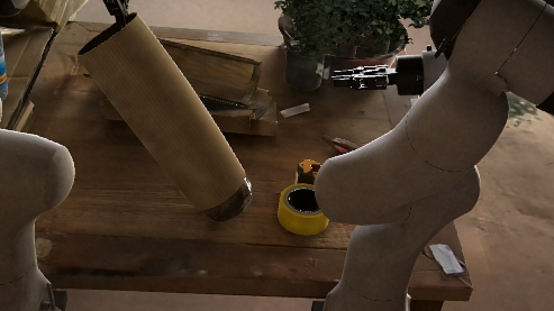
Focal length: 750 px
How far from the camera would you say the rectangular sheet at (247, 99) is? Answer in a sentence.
The rectangular sheet at (247, 99) appears at a camera distance of 1.89 meters.
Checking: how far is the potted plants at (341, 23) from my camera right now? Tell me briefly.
The potted plants at (341, 23) sit 1.90 meters from the camera.
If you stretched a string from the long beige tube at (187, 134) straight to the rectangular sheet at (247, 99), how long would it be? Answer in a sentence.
A straight line from the long beige tube at (187, 134) to the rectangular sheet at (247, 99) would be 0.50 meters long.
